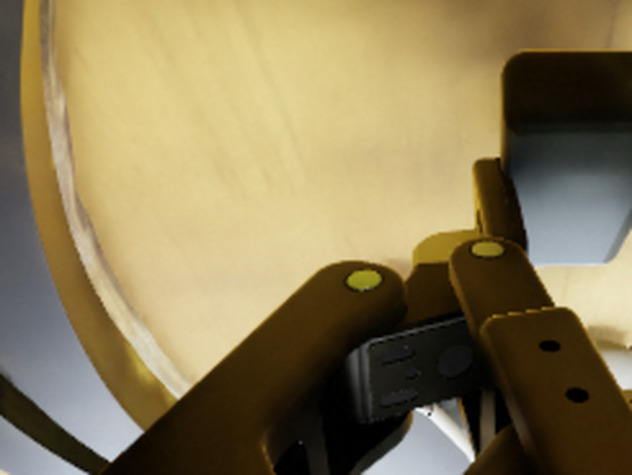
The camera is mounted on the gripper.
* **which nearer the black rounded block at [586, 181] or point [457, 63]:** The black rounded block at [586, 181]
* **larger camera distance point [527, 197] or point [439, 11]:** Point [439, 11]
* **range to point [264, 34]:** 18.1 cm
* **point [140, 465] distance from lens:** 8.7 cm
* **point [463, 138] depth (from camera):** 21.0 cm
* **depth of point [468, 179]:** 22.5 cm
